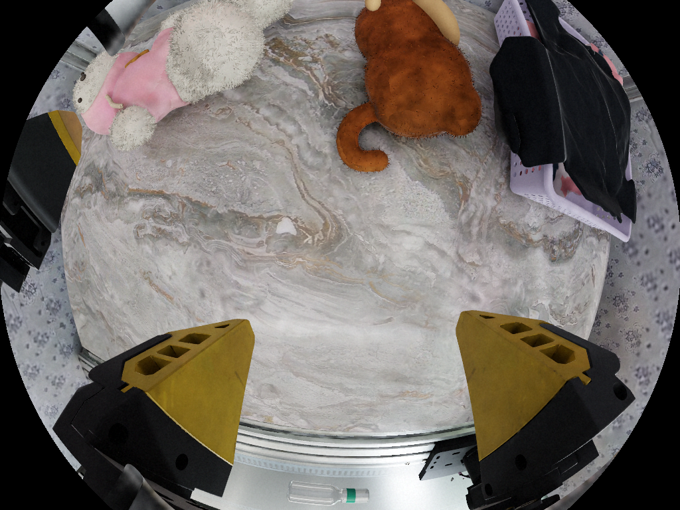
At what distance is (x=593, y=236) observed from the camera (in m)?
0.238

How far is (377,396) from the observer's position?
0.893ft

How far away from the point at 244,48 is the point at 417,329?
1.015 ft

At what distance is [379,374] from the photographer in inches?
10.47

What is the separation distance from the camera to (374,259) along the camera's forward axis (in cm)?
24.3

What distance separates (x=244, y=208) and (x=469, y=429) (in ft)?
1.657

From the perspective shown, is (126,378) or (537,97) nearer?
(126,378)

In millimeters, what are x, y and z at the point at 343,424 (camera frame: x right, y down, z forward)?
(5, 245, 281)

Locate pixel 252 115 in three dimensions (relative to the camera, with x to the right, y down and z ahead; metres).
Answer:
(-0.098, -0.156, 0.218)

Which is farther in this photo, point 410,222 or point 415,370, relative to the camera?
point 415,370

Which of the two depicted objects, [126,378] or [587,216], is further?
[587,216]

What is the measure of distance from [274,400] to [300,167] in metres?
0.298

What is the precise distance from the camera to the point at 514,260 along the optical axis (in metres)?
0.244

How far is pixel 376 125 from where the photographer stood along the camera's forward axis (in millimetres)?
221

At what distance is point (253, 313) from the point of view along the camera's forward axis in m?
0.253

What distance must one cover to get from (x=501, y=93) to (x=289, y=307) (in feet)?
1.077

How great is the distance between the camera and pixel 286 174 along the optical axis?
229 millimetres
